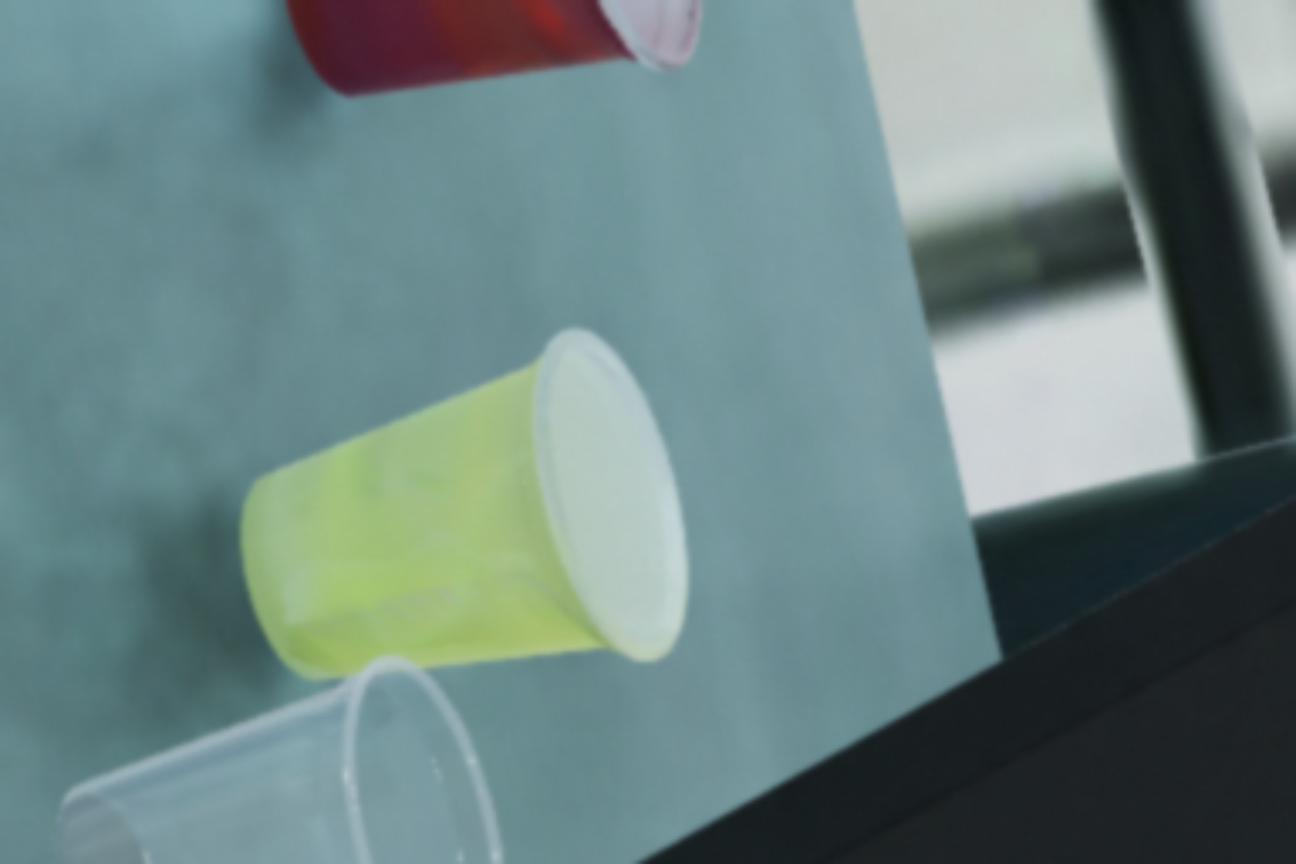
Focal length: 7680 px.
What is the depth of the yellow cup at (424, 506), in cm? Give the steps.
Physical span ≈ 9.8 cm
Endpoints: (243, 517), (677, 491)
Span in the image = √((677 - 243)² + (517 - 491)²) = 435 px
Depth = focal length × physical span / span in the image = 7680 × 9.8 / 435 = 173.0 cm
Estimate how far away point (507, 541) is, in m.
1.66
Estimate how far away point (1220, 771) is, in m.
1.22
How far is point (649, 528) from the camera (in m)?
1.71
